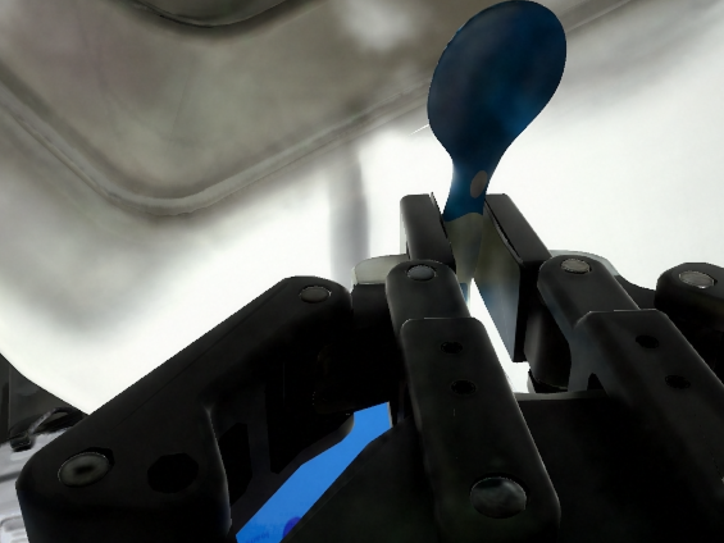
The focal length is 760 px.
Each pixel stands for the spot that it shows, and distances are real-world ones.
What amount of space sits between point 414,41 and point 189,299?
133mm

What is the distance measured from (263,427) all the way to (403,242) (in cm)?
6.6

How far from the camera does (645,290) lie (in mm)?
133

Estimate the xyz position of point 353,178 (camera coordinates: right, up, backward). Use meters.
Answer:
(-0.003, 0.035, -0.283)

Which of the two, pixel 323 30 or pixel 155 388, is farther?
pixel 323 30

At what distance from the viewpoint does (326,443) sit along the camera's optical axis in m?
0.126

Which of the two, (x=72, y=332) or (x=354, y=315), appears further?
(x=72, y=332)

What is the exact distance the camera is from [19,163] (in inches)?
10.57

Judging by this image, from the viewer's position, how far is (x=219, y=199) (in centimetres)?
28.6

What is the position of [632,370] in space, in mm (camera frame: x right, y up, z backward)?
(33, -12, -94)

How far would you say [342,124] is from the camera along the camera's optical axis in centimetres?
28.1

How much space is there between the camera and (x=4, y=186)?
0.272 m

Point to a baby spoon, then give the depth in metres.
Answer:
(464, 110), 0.137 metres

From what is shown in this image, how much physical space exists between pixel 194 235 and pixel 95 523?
213mm

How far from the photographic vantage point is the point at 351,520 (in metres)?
0.082

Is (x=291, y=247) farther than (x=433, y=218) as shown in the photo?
Yes

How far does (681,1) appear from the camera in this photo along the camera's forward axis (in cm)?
26.3

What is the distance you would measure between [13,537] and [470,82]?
2.031 ft
